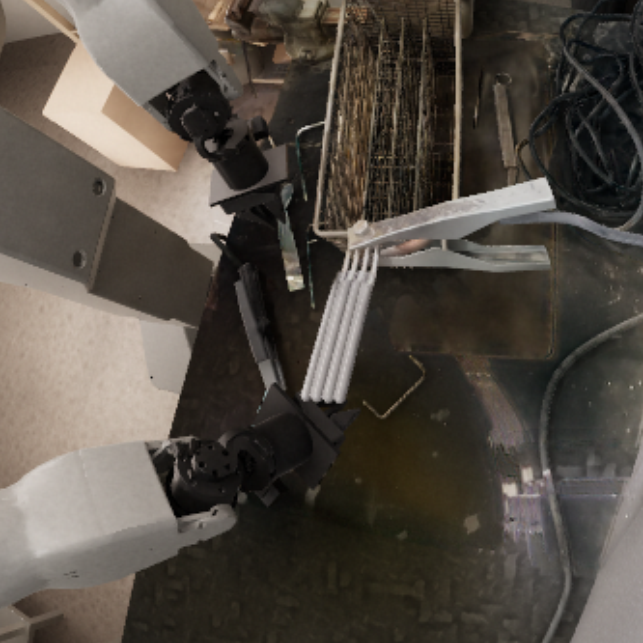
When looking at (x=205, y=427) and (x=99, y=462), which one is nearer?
(x=99, y=462)

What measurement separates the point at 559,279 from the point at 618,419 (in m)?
0.193

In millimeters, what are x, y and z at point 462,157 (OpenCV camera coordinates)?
(192, -234, 755)

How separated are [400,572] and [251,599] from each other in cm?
21.7

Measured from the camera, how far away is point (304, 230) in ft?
2.633

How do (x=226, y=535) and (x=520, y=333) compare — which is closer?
(x=520, y=333)

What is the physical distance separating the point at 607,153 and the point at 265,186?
18.13 inches

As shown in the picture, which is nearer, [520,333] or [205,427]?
[520,333]

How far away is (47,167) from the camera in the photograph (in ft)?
2.407

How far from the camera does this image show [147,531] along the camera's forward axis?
0.406m

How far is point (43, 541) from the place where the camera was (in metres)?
0.371

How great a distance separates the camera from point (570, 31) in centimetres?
75.0

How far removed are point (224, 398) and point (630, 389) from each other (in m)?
0.543

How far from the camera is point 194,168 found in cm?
232.0

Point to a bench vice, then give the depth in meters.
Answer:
(271, 20), 0.811 meters

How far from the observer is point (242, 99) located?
7.638ft

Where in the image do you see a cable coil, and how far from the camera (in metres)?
(566, 47), 0.650 metres

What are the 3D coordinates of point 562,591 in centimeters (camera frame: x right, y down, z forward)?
(30.0, 32.3, 59.3)

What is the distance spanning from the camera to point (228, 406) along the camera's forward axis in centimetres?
78.1
